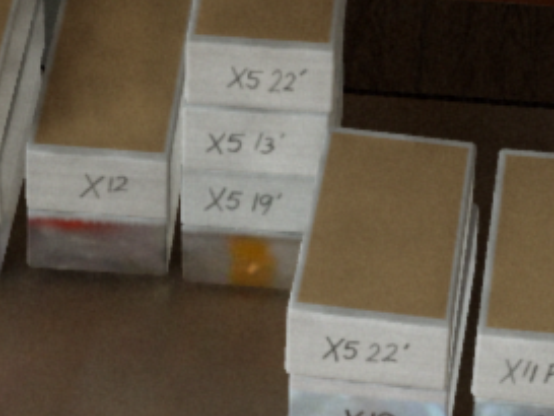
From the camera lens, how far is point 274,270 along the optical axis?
70.02 inches

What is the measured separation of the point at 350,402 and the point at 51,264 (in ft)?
0.936

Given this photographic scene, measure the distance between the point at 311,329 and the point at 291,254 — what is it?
8.31 inches

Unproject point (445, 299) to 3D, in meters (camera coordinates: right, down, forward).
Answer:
(0.094, 0.051, 1.571)

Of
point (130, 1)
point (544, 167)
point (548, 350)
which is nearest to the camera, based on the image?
point (548, 350)

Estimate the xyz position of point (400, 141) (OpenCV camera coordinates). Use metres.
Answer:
(0.074, -0.040, 1.695)

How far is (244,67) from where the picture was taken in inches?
66.50

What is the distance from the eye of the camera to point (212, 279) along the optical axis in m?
1.787

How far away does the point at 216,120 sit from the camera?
5.610 feet

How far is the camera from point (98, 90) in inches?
70.52

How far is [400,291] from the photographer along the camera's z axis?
1.575 meters

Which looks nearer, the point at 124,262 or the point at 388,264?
the point at 388,264

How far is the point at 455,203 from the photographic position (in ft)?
5.397

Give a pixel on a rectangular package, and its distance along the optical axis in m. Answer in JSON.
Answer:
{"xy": [419, 189], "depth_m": 1.655}

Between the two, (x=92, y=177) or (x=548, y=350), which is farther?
(x=92, y=177)

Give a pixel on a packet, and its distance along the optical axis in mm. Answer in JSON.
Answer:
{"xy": [279, 260], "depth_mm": 1773}

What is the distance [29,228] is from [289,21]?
220mm

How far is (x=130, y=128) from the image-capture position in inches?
69.39

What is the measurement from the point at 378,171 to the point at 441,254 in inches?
3.42
